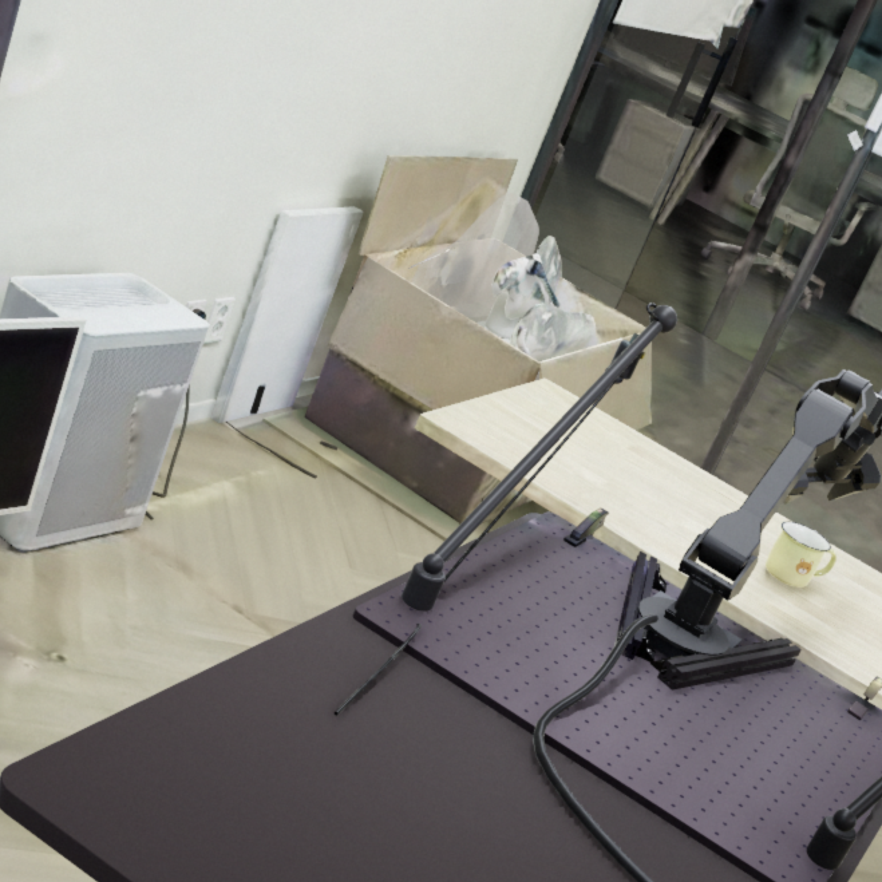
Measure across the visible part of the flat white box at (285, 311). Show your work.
Real size ≈ 60.0 cm
Opposite edges: (247, 416), (323, 209)
Size in the image = √((323 − 247)² + (416 − 209)²) = 221 px
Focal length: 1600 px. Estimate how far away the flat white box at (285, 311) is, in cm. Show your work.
Distance from the camera = focal length × real size ÷ size in the image = 1600 × 60.0 ÷ 221 = 434.4 cm
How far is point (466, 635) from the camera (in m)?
2.044
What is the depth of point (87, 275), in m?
3.324
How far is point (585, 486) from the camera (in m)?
2.871
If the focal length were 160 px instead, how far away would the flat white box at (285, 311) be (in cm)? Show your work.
Distance from the camera = focal length × real size ÷ size in the image = 160 × 60.0 ÷ 221 = 43.4 cm
